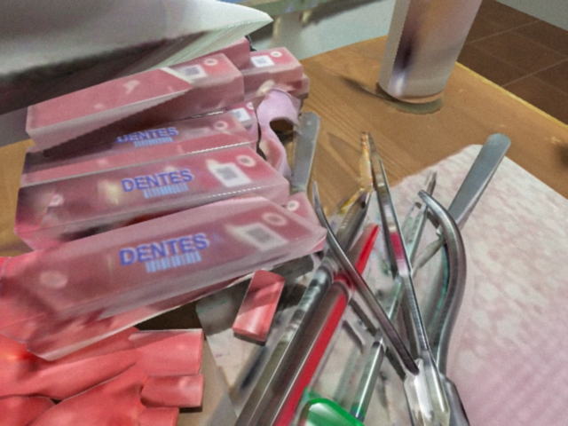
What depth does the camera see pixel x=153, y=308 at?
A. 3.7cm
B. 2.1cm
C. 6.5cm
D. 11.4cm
D
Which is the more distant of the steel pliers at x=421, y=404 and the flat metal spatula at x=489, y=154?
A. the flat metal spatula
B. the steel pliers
A
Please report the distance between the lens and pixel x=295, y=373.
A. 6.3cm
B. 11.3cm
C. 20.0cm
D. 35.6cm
B
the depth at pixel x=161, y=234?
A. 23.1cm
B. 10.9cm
B
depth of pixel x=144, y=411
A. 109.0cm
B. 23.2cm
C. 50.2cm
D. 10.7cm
D
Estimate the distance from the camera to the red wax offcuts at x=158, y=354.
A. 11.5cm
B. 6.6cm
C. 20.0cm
A
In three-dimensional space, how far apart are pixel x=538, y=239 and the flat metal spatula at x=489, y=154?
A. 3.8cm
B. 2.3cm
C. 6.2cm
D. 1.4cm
C
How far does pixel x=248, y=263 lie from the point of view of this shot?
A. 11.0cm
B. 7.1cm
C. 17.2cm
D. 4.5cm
A
